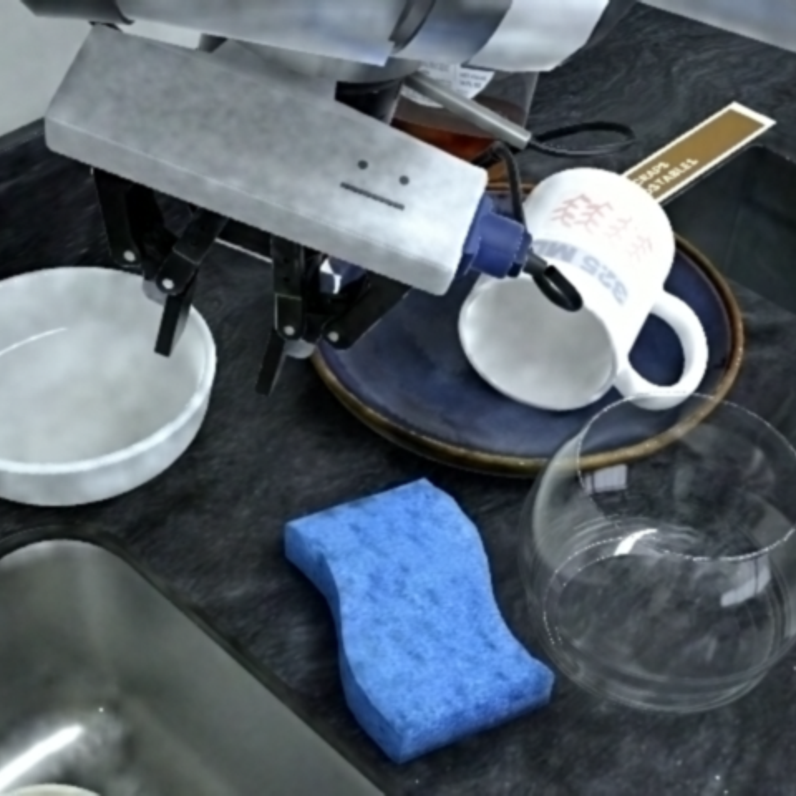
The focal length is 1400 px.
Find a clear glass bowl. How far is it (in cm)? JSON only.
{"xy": [634, 606], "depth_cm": 51.4}
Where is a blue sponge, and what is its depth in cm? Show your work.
Position in the image: (446, 644)
Edge pixels: (338, 646), (490, 583)
Apparent size = √((490 − 338)² + (646 − 583)²) = 165 px
True size ≈ 7.1 cm
Distance = focal length × true size ÷ apparent size = 1400 × 7.1 ÷ 165 = 60.2 cm
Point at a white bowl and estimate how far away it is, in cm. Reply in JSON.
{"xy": [97, 410], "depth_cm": 67.8}
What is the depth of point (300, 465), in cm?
66.6
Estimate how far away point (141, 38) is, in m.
0.436
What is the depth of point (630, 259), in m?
0.660
